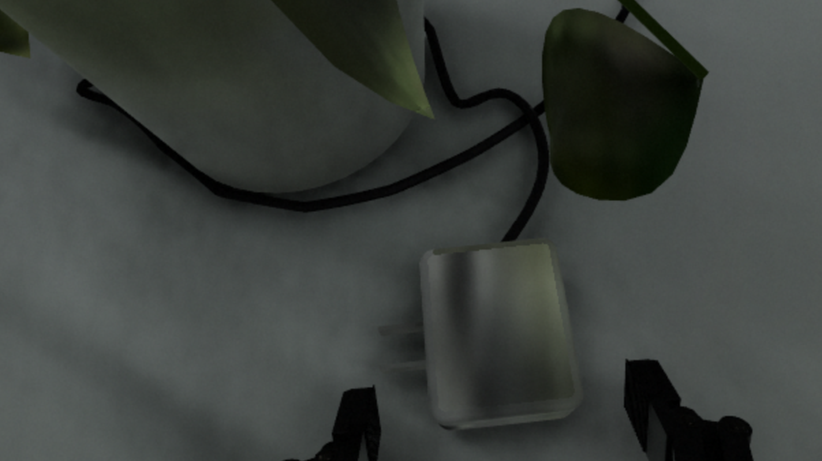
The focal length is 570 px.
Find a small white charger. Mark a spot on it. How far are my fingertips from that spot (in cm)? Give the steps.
Where the fingertips would meet: at (500, 389), depth ≈ 16.7 cm
Small white charger: at (525, 344), depth ≈ 17.2 cm
Forward = object depth − fingertip depth = 17.2 − 16.7 = 0.5 cm
Right of the fingertips ≈ 0.8 cm
Down from the fingertips ≈ -1.2 cm
Total distance = √(forward² + right² + down²) = √(0.5² + 0.8² + (-1.2)²) = 1.5 cm
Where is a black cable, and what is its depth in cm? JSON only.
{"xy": [430, 32], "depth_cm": 25.5}
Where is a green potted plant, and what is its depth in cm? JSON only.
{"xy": [327, 49], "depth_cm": 3.9}
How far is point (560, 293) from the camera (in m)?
0.179
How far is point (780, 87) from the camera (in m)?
0.249
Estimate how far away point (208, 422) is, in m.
0.196
